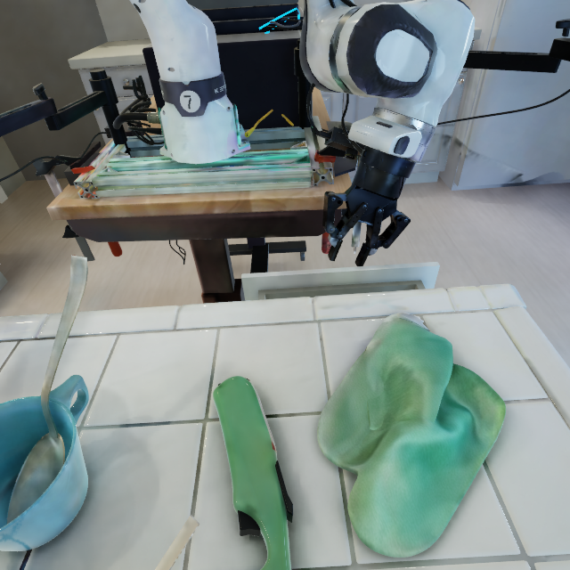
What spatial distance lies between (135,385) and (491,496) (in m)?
0.314

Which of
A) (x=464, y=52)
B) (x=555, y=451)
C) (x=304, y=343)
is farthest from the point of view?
(x=464, y=52)

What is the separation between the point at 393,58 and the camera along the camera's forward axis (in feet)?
1.350

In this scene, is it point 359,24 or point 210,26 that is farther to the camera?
point 210,26

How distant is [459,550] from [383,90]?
448 mm

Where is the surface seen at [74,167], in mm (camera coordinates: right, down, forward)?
(-440, -244, 775)

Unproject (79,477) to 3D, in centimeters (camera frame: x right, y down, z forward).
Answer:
(-14.7, 13.8, 26.6)

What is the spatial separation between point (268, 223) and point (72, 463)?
57.8 cm

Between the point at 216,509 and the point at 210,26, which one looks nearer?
the point at 216,509

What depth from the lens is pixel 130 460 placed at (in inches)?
12.01

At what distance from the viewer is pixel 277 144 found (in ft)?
2.924

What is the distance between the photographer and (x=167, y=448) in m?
0.311

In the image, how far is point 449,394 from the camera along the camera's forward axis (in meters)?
0.327

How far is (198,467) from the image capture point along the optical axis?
0.979 ft

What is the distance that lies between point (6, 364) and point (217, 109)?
20.96 inches

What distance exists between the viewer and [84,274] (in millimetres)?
281

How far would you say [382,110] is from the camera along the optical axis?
49.0 centimetres

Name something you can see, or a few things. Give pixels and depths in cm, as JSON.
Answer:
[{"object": "green lighter", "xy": [260, 502], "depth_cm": 25.6}, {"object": "green cloth", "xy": [413, 433], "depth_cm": 27.4}, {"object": "thin wooden stick", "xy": [172, 551], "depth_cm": 17.7}, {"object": "spoon", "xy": [48, 467], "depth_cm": 28.1}]
